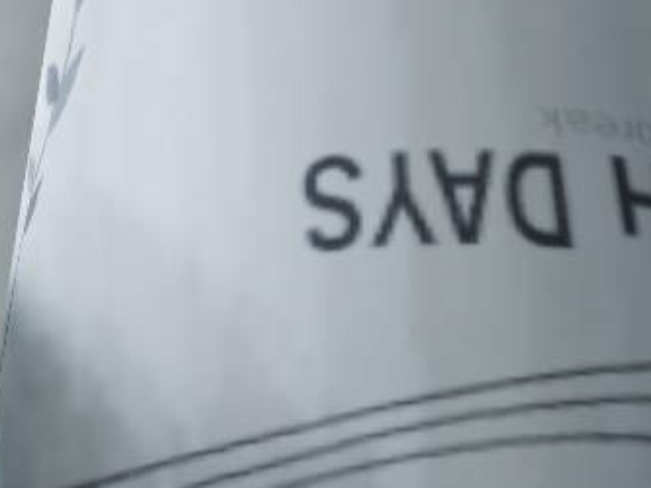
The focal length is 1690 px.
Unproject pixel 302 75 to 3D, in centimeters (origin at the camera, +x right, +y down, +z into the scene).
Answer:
(-0.1, -1.1, 10.8)

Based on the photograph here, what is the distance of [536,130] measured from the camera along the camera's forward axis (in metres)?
0.105

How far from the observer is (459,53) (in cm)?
10.7

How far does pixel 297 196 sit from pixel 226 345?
10mm

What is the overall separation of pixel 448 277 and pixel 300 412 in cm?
1.2

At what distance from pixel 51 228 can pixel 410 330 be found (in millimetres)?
30

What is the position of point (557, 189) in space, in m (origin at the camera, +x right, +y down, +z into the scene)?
(0.014, -0.003, 0.104)

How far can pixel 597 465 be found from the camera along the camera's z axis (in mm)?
95

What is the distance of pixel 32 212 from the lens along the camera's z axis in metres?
0.121

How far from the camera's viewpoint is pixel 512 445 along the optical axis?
95mm

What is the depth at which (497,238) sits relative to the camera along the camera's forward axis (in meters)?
0.101

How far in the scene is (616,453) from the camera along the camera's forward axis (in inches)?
3.77

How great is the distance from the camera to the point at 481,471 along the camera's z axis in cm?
9.4

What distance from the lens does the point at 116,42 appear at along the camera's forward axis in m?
0.118

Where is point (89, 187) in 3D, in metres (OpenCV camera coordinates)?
(-0.016, -0.004, 0.113)
